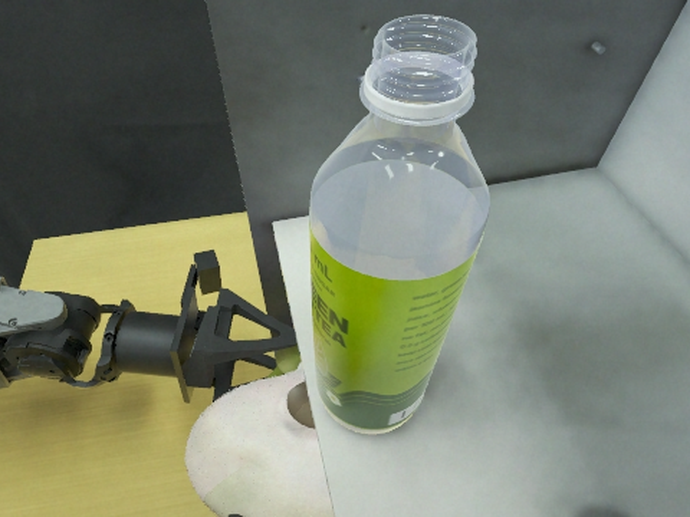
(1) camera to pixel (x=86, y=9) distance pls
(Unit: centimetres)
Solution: around 90.4 centimeters
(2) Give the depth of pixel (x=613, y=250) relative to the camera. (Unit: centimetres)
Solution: around 34.7 centimeters
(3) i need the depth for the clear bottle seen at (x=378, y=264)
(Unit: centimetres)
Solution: around 14.3 centimeters
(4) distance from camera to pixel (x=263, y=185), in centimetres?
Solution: around 33.1 centimeters
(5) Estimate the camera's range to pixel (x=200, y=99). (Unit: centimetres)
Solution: around 107.0 centimeters
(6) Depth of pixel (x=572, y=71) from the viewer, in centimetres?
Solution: around 32.7 centimeters
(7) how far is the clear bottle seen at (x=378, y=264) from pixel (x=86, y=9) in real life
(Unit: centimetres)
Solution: around 105.9 centimeters
